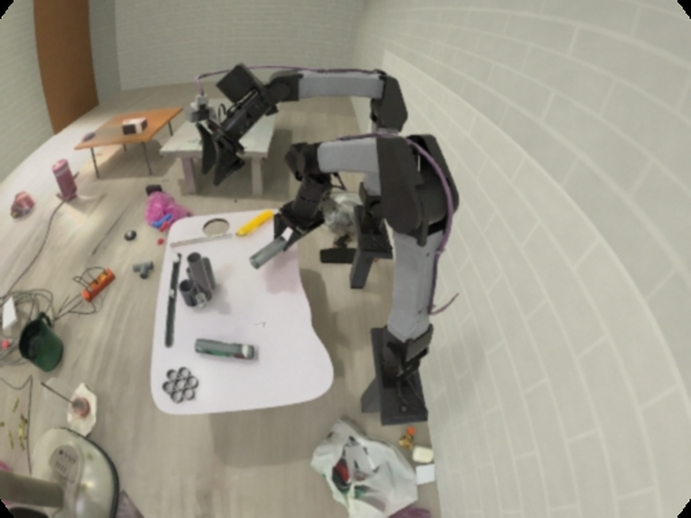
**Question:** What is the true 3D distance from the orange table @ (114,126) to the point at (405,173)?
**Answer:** 192.3cm

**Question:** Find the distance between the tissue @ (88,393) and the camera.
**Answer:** 58.5cm

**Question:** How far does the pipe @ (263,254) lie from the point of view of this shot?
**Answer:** 64.4cm

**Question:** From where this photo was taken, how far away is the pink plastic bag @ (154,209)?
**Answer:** 112.8cm

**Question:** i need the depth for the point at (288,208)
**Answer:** 63.7cm

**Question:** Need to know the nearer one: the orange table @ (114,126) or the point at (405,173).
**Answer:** the point at (405,173)

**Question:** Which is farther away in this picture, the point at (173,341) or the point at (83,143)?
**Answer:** the point at (83,143)

